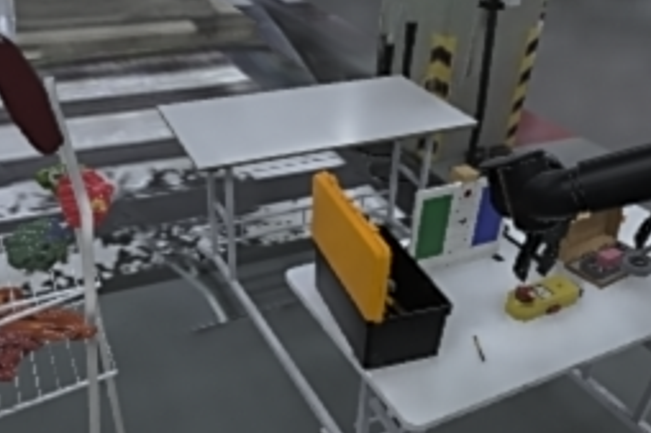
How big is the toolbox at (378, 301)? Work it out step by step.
Actual span ≈ 41.0 cm
Edge pixels: (310, 222), (427, 358)
Span in the image = √((427 - 310)² + (358 - 222)²) = 179 px
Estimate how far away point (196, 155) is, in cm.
222.4
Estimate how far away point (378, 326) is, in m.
1.26
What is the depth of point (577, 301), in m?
1.56
